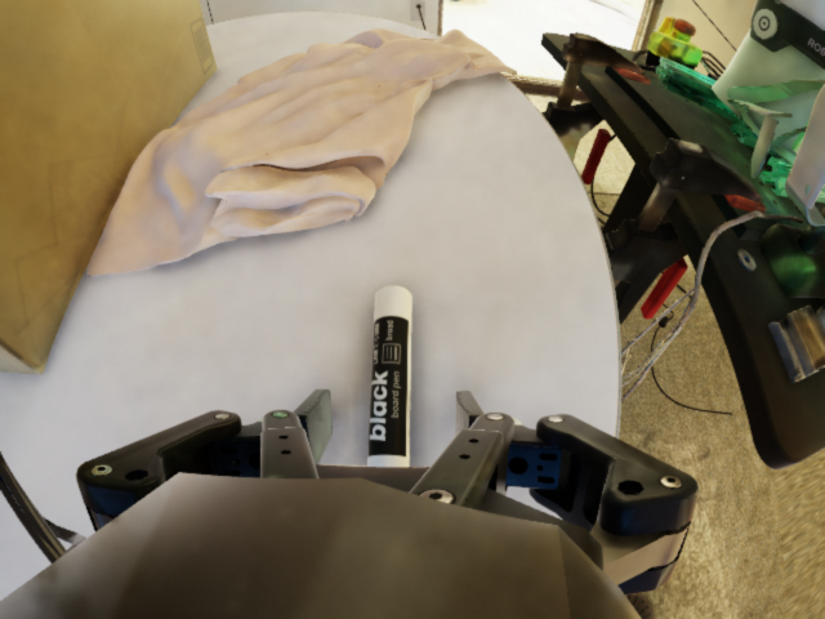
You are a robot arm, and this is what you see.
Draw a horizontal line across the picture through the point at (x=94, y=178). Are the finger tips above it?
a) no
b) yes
a) no
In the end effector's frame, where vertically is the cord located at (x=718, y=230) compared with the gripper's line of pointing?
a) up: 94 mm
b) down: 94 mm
a) up: 94 mm
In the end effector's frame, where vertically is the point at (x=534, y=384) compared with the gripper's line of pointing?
up: 6 mm
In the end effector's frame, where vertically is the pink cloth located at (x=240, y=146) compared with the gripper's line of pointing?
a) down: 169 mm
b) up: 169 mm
b) up: 169 mm
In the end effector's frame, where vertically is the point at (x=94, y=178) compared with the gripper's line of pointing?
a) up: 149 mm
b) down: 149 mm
a) up: 149 mm
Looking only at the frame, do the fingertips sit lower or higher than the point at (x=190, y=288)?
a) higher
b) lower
b) lower
